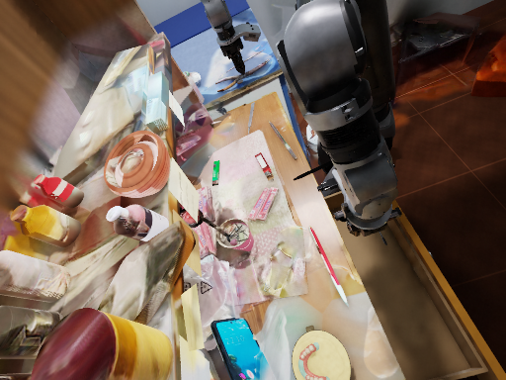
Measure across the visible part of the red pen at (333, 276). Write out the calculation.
Physical size ~ 16.2 cm
Edges: (308, 225), (348, 306)
Size in pixels = sqrt((348 - 308)**2 + (306 - 225)**2) = 90 px
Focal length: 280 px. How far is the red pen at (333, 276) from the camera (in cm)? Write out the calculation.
Distance = focal length * physical size / size in pixels = 280 * 16.2 / 90 = 50.4 cm
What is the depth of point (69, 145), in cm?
46.2
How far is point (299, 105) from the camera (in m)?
0.268
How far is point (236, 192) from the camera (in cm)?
68.5
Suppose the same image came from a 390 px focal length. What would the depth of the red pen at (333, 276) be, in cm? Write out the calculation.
Distance = focal length * physical size / size in pixels = 390 * 16.2 / 90 = 70.2 cm
